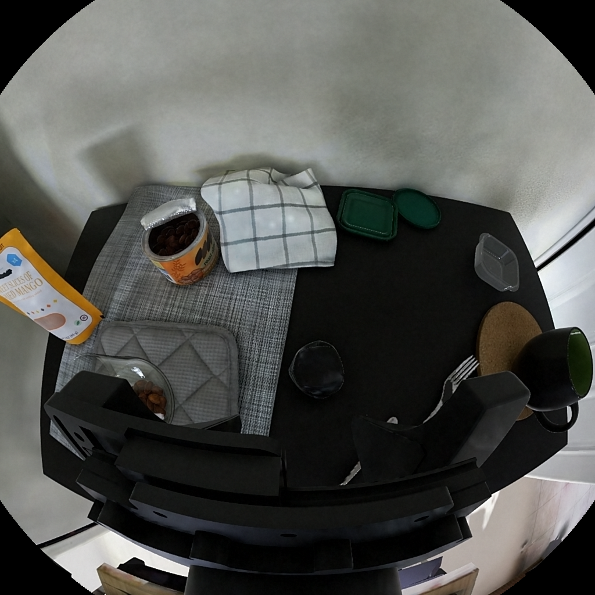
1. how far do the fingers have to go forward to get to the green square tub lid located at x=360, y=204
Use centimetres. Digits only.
27.9
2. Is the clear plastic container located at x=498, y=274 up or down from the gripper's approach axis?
up
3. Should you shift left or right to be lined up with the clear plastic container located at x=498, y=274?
right
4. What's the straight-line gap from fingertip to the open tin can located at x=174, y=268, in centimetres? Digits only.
21.2
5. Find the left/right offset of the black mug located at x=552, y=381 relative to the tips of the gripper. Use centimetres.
28.5 to the right
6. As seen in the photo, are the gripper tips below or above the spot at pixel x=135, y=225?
below
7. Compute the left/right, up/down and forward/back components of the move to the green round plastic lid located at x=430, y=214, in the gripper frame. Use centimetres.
22.3 to the right, then 12.2 up, then 28.2 forward
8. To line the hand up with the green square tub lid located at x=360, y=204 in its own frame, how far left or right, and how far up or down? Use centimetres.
9.7 to the right, then 12.6 up
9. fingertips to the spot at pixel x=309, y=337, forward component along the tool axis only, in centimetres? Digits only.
13.4
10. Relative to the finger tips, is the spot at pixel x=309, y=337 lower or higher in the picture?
higher
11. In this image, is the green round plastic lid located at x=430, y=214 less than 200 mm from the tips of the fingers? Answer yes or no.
no
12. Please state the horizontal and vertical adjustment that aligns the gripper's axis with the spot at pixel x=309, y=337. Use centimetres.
1.4 to the right, then 1.8 down
